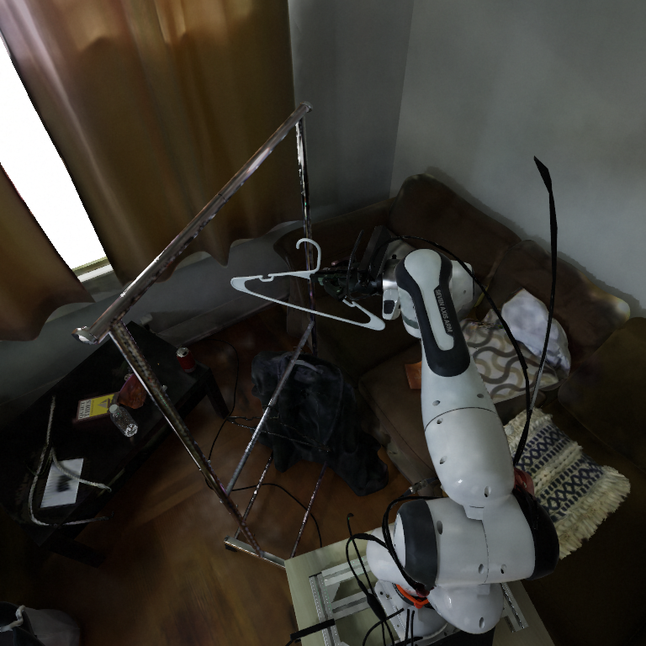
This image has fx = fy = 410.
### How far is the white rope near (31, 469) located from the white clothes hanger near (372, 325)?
about 5.0 ft

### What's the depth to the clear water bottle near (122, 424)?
about 5.4 ft

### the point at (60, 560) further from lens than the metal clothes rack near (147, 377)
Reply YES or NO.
YES

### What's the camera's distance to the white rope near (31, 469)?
about 5.3 ft

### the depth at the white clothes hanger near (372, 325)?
about 3.4 ft

